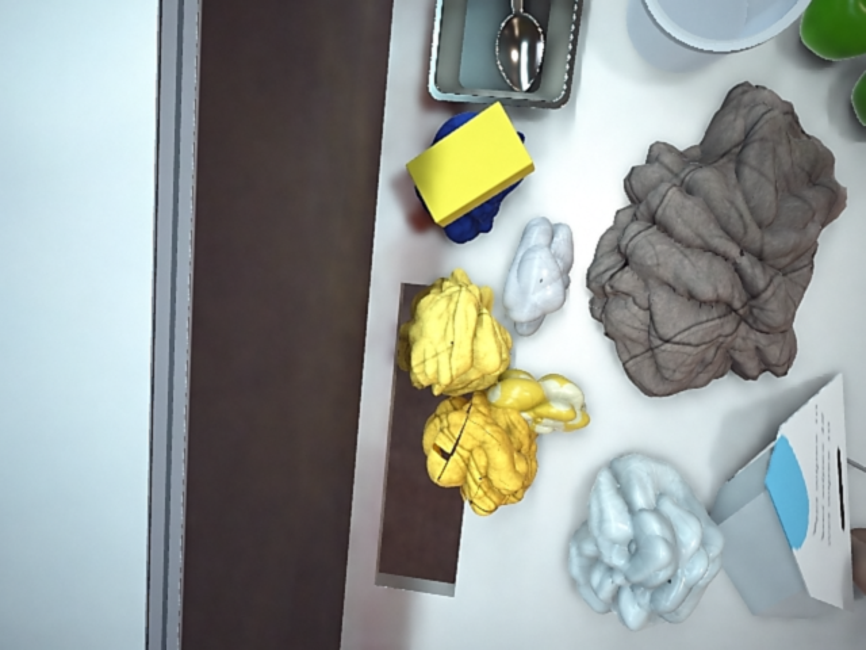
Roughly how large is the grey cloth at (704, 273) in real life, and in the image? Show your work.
Real span ≈ 30.7 cm
Edge pixels: (663, 396), (767, 89)
Span in the image = √((767 − 663)² + (396 − 89)²) = 324 px
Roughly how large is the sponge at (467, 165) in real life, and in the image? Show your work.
Real span ≈ 10.0 cm
Edge pixels: (420, 195), (518, 135)
Span in the image = √((518 − 420)² + (195 − 135)²) = 115 px
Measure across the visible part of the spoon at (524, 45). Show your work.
Real span ≈ 4.8 cm
Edge pixels: (496, 41), (543, 49)
Span in the image = √((543 − 496)² + (49 − 41)²) = 48 px
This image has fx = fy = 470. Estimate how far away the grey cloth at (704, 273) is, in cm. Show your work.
Depth = focal length × real span ÷ span in the image = 470 × 30.7 ÷ 324 = 44.5 cm
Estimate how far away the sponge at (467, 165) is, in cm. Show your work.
Depth = focal length × real span ÷ span in the image = 470 × 10.0 ÷ 115 = 40.9 cm
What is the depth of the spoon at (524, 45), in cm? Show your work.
Depth = focal length × real span ÷ span in the image = 470 × 4.8 ÷ 48 = 47.0 cm
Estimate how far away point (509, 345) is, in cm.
50.2
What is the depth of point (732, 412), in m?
0.512
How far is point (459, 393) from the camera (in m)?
0.530
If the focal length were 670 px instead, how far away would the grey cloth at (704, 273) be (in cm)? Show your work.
Depth = focal length × real span ÷ span in the image = 670 × 30.7 ÷ 324 = 63.5 cm
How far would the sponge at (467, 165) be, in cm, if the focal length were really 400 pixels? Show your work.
Depth = focal length × real span ÷ span in the image = 400 × 10.0 ÷ 115 = 34.8 cm
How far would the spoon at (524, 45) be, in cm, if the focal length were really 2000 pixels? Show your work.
Depth = focal length × real span ÷ span in the image = 2000 × 4.8 ÷ 48 = 200.0 cm
